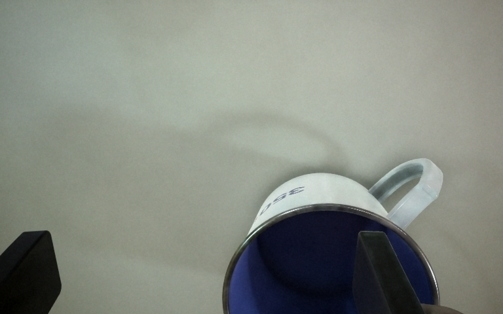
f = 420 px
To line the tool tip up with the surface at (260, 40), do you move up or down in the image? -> up
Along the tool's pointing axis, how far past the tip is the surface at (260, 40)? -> 15.2 cm
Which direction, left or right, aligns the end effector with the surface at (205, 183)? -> left
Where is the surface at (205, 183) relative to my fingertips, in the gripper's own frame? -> left by 1.7 cm / down by 5.2 cm / forward by 13.8 cm
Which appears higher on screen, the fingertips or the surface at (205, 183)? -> the surface at (205, 183)
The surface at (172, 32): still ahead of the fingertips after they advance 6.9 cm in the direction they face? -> yep
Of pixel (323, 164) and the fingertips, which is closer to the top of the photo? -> pixel (323, 164)
